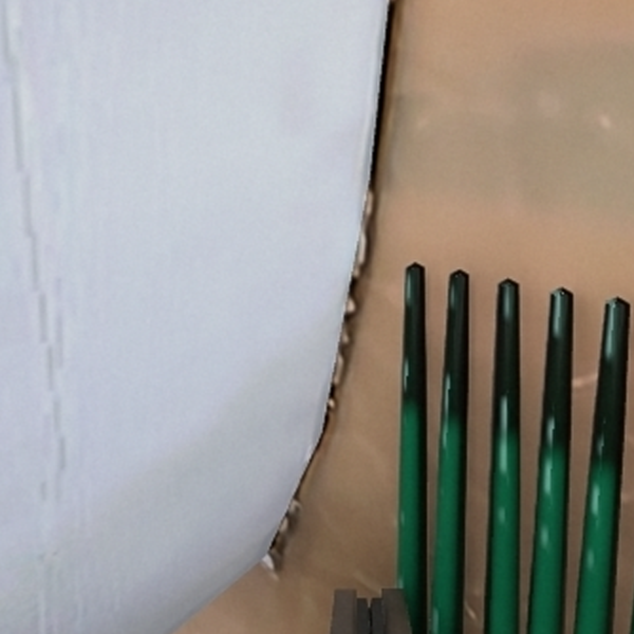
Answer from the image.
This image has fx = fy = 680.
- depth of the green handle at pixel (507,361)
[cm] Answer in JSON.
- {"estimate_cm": 11.0}
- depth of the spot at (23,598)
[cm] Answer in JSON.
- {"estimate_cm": 11.2}
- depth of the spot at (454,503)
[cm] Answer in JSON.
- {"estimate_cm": 12.4}
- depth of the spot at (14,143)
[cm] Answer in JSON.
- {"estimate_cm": 8.1}
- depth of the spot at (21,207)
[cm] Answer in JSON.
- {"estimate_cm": 8.5}
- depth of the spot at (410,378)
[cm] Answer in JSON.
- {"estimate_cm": 12.3}
